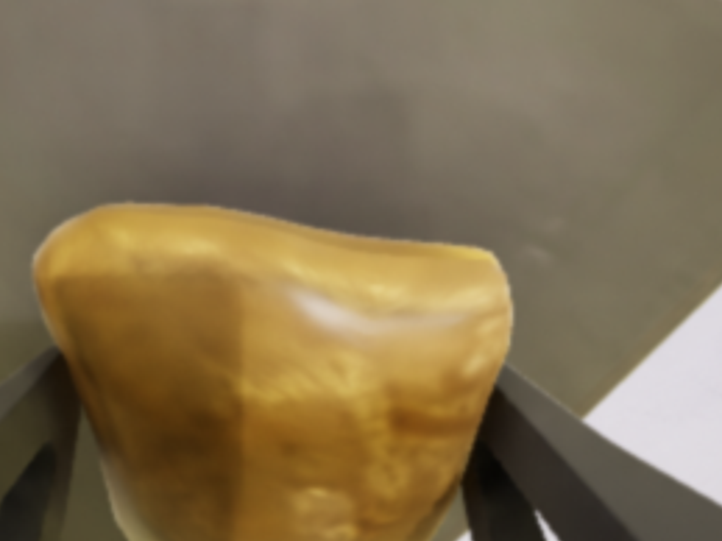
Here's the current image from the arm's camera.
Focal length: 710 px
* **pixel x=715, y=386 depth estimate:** 34 cm
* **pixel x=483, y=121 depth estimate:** 13 cm
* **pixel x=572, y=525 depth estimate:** 8 cm
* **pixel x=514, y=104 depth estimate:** 12 cm
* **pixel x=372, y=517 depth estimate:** 10 cm
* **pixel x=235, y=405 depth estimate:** 9 cm
